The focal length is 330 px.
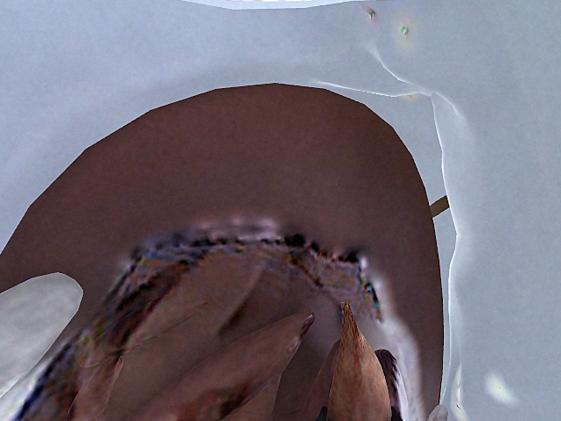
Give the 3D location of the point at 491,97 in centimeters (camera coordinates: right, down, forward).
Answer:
(9.1, -4.9, 12.5)

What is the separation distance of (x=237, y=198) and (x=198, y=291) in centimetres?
4.5

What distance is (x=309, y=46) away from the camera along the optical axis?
0.176 metres

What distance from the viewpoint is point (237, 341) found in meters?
0.160

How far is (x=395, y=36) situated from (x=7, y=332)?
17.9cm

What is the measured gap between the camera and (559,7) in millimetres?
68

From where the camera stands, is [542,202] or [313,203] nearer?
[542,202]

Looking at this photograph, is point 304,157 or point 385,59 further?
point 304,157

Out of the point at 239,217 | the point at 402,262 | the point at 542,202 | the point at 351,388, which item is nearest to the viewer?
the point at 542,202

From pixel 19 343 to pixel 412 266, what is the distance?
0.619ft

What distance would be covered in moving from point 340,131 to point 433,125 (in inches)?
4.57

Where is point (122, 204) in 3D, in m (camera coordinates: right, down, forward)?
(-0.067, -0.003, 0.165)

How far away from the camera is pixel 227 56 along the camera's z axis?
0.174 metres

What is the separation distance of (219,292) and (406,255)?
0.392ft

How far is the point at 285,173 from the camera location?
6.79 inches

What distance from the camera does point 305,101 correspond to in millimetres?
176

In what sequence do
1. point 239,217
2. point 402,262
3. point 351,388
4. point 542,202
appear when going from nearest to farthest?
point 542,202 → point 351,388 → point 239,217 → point 402,262

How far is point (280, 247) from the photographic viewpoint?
165mm

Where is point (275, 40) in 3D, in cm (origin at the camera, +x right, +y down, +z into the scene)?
(-0.1, -8.7, 16.9)

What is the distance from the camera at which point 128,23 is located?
0.133 metres

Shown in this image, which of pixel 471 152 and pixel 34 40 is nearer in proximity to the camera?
pixel 34 40

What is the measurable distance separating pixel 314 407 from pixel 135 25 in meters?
0.185

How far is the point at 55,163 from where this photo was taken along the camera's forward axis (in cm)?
21.1
